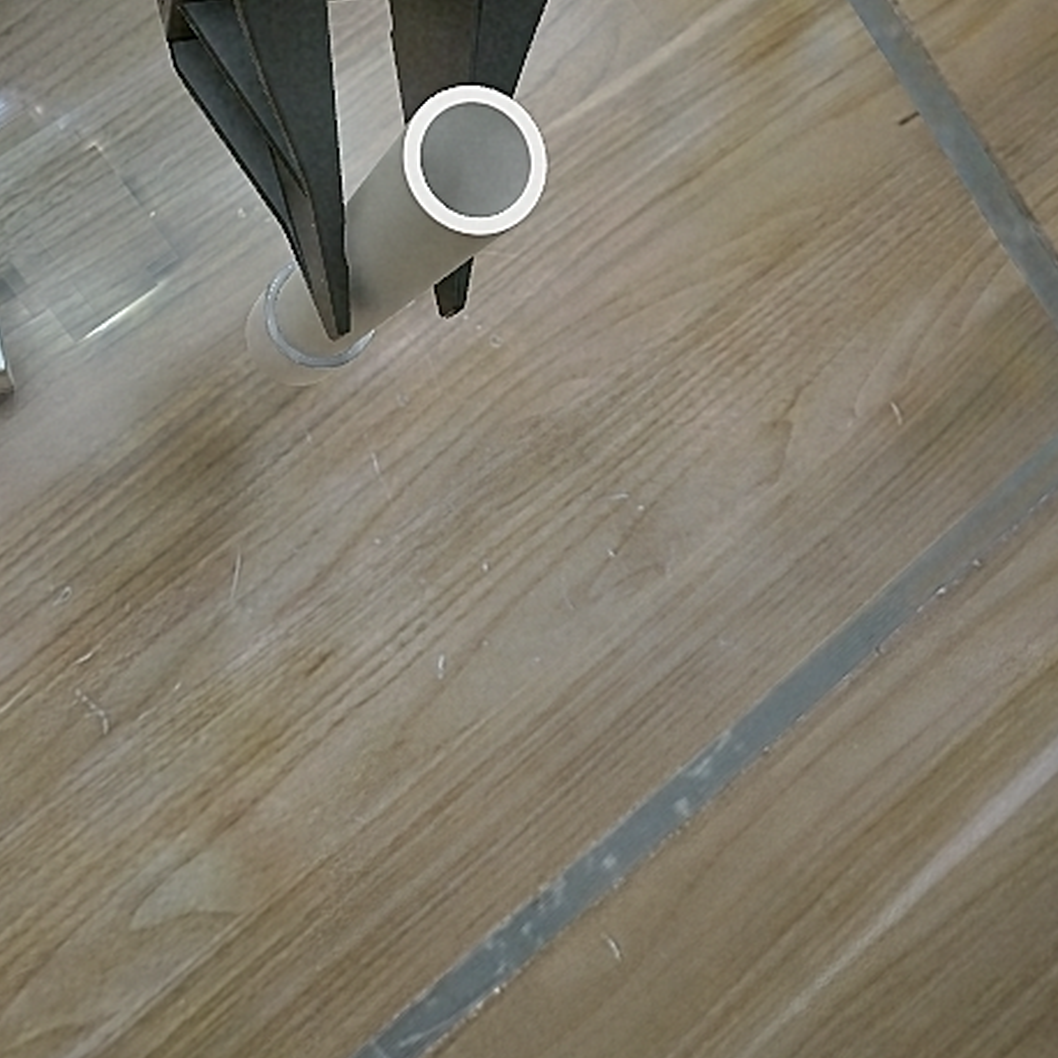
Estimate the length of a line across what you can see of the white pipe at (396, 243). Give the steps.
Real size: about 2.5 cm
Opposite edges: (351, 198), (436, 283)
Apparent size = sqrt((436 - 351)^2 + (283 - 198)^2) = 120 px
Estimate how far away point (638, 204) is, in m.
0.528
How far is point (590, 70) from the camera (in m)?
0.526
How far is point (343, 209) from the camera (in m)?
0.272
